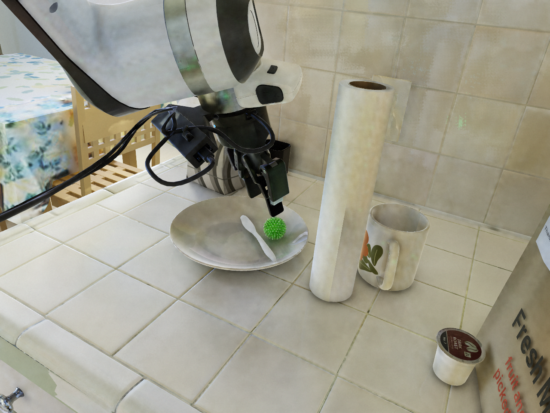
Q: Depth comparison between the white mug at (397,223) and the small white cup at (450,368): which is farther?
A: Looks like the white mug.
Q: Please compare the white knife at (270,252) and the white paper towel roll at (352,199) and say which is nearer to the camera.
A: It's the white paper towel roll.
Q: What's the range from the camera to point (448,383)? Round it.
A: Approximately 44 centimetres.
